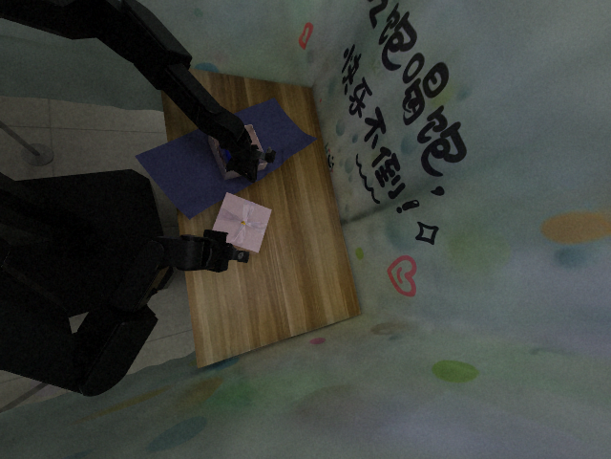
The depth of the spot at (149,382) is 27.2 inches.
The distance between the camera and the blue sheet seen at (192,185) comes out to 30.6 inches.
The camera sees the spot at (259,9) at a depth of 28.2 inches.
